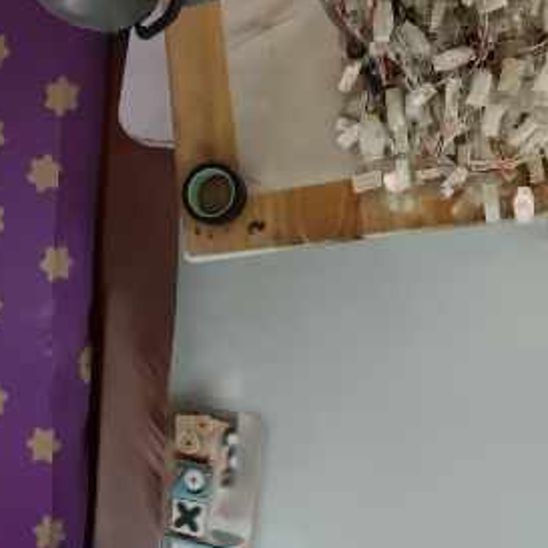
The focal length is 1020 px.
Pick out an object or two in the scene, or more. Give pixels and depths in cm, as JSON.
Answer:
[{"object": "black tape roll", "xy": [219, 219], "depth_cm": 85.5}]

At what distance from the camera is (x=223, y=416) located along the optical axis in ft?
5.69

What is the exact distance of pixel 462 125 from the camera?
0.80m

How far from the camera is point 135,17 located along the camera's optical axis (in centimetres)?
66.0

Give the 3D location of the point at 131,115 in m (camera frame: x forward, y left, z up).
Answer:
(0.927, 0.129, 0.143)

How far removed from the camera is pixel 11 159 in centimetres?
133.8

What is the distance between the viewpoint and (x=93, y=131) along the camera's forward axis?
134.3 cm

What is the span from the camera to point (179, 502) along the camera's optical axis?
5.671 ft

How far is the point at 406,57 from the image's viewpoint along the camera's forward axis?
0.82 m

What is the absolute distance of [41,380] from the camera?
1309mm
